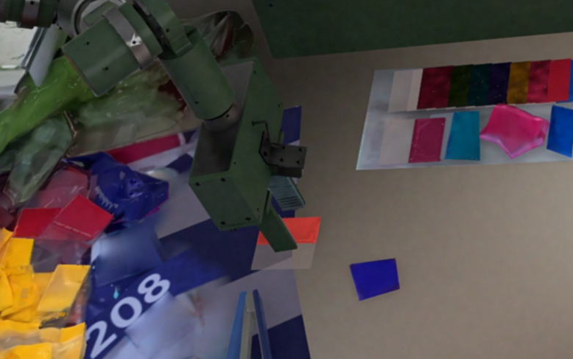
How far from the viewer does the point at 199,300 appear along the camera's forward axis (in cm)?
153.3

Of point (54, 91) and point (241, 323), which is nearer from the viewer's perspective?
point (241, 323)

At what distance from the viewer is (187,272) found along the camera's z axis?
156.2 cm

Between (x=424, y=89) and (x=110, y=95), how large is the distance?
356 millimetres

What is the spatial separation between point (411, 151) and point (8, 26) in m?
0.489

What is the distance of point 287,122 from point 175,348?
0.302 metres

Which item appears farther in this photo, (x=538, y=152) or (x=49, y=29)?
(x=49, y=29)

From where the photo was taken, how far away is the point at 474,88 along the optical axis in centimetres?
162.3

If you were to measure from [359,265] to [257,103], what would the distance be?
0.187 meters

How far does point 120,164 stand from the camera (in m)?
1.676

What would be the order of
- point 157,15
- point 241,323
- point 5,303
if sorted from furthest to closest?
point 5,303 > point 241,323 > point 157,15

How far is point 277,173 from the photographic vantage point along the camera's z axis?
1477mm

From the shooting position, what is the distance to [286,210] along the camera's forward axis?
1584mm

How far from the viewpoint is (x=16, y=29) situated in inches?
68.53

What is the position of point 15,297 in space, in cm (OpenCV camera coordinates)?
(-27.4, 11.9, 157.9)

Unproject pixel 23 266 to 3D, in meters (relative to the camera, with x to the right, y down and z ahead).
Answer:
(-0.273, 0.090, 1.620)

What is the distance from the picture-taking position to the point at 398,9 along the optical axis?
158.1cm
